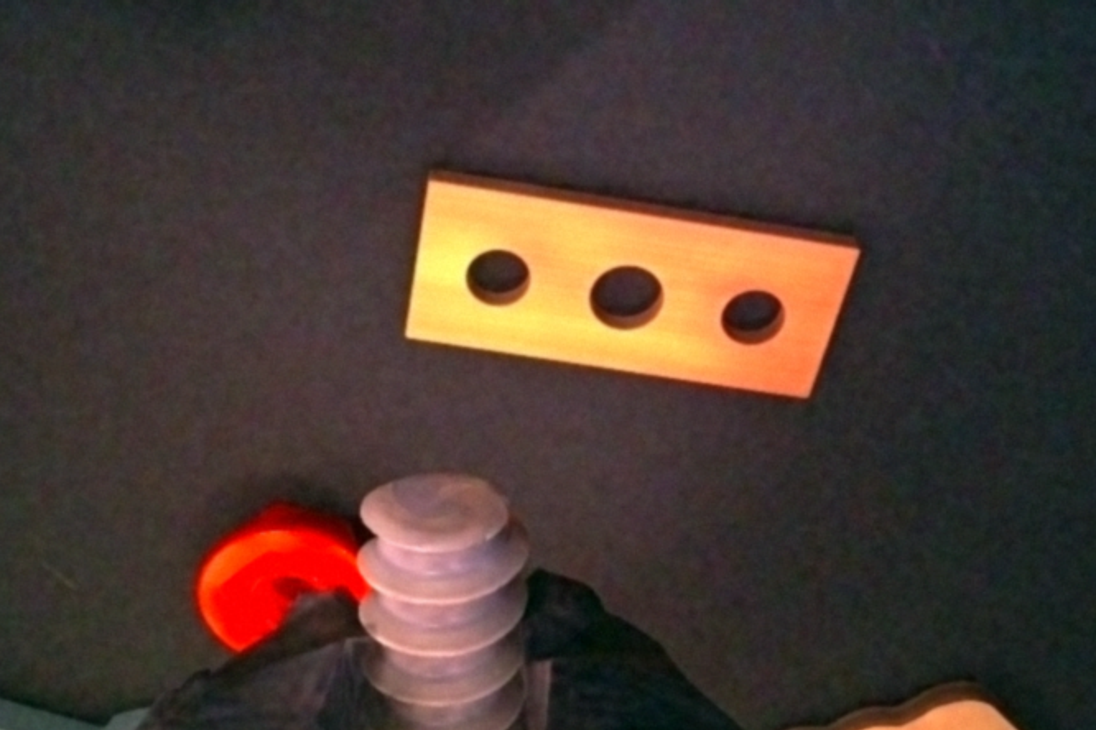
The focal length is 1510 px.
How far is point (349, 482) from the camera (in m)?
0.28
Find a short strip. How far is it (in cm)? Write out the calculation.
Location: (808, 275)
Edges: (418, 252), (837, 316)
Size in the image = sqrt((837 - 418)**2 + (316 - 252)**2) = 424 px
Real size ~ 7.0 cm
Depth = focal length * real size / size in the image = 1510 * 7.0 / 424 = 24.9 cm
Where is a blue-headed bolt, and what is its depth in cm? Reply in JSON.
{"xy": [430, 697], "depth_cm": 10.0}
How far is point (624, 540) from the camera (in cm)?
28.8
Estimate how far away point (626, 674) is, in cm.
9.3
